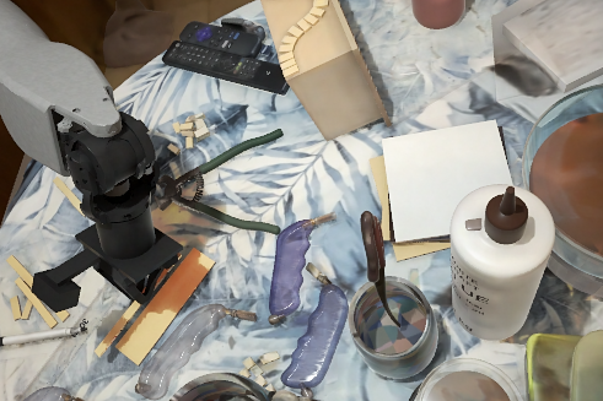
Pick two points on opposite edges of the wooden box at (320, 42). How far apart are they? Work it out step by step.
True size ~ 9.3 cm
Endpoints: (279, 60), (351, 29)
Apparent size = sqrt((351 - 279)**2 + (60 - 29)**2) = 78 px
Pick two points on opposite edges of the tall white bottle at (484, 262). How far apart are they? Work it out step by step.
True size ~ 8.2 cm
Endpoints: (451, 262), (547, 262)
Apparent size = 547 - 451 = 96 px
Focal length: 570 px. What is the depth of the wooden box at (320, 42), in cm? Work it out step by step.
Distance from the camera = focal length * true size / apparent size = 570 * 9.3 / 78 = 68.0 cm
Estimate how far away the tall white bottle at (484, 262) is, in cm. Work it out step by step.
Distance from the camera = focal length * true size / apparent size = 570 * 8.2 / 96 = 48.7 cm
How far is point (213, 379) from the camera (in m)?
0.528
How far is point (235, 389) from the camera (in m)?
0.561
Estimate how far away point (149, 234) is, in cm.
61.2
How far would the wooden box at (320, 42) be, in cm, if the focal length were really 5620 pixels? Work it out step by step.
Distance from the camera = focal length * true size / apparent size = 5620 * 9.3 / 78 = 670.1 cm
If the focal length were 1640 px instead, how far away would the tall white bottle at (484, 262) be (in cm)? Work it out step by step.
Distance from the camera = focal length * true size / apparent size = 1640 * 8.2 / 96 = 140.1 cm
